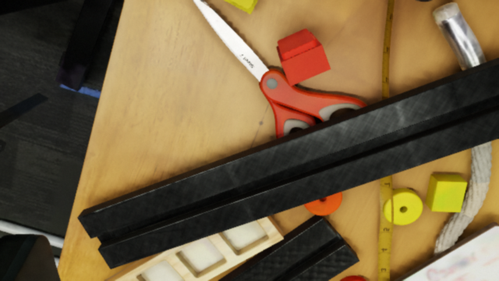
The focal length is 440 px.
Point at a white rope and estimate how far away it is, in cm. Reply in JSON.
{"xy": [481, 162], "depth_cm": 39.7}
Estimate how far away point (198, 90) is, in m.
0.390
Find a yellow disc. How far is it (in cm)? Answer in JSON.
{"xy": [404, 215], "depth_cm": 42.3}
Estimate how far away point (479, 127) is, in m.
0.366
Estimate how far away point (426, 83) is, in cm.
38.4
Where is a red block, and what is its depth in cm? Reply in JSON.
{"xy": [309, 51], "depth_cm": 31.2}
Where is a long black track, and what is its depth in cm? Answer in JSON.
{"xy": [280, 178], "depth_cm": 40.0}
